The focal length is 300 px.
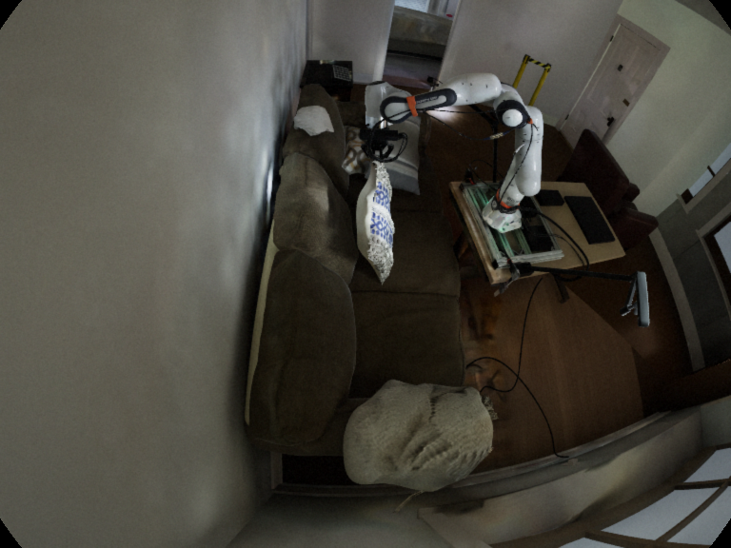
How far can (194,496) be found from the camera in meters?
0.489

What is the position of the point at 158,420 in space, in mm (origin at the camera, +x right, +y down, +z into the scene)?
(-385, 272, 426)

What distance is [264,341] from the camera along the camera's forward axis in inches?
36.83

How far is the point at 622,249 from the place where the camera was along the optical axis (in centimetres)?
149.3

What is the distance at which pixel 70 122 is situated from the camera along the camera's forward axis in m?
0.207

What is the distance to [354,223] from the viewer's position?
1.682m

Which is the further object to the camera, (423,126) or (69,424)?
(423,126)

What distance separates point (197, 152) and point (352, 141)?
1.244 metres

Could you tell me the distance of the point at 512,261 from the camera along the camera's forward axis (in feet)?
4.213

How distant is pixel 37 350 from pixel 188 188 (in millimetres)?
489

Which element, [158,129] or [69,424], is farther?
[158,129]

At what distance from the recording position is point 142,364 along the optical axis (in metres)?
0.404

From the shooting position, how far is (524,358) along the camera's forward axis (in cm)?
188.1

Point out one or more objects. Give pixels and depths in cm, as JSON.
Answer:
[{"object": "white cloth", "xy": [312, 125], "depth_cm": 142.9}, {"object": "cream throw blanket", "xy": [444, 419], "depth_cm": 89.1}]

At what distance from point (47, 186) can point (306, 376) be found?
0.861 metres

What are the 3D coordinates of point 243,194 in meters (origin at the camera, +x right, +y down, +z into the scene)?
(-0.442, -0.287, 1.010)

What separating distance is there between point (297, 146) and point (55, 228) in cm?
129.9

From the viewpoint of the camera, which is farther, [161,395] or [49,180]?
[161,395]
